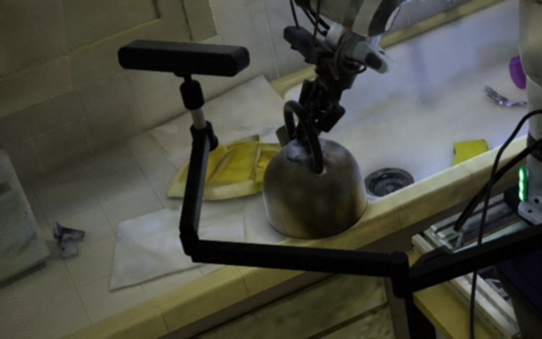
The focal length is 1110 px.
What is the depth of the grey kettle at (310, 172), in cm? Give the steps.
Physical size: about 25.7 cm
Edges: (295, 100), (324, 238)
Size in the image = sqrt((324 - 295)^2 + (238 - 100)^2) = 141 px
Distance = focal length * physical size / size in the image = 1110 * 25.7 / 141 = 202.3 cm
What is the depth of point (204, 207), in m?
2.180
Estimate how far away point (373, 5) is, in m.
1.812
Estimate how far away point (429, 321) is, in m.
1.927
